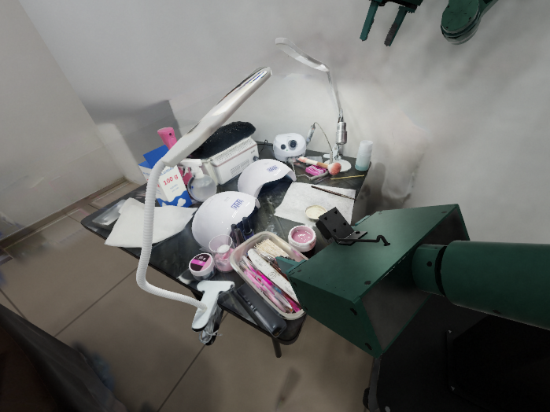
> What depth would a depth sensor at the camera report for the white paper towel sheet seen at (296, 208) (meters)?
0.626
> What is the distance between the point at (537, 382) and the white dust collector seen at (241, 151), measured point to point (meters)?
0.935
> Seen from the camera, which is farther off, the white dust collector seen at (241, 151) or the point at (193, 263)?
white dust collector seen at (241, 151)
> If I'm looking through this camera, how far away is the white uv lamp seen at (219, 210) (meters)?
0.515
> Determine the distance from the white uv lamp seen at (219, 210) to the white paper towel sheet seen at (296, 208). In meters, please.
0.227
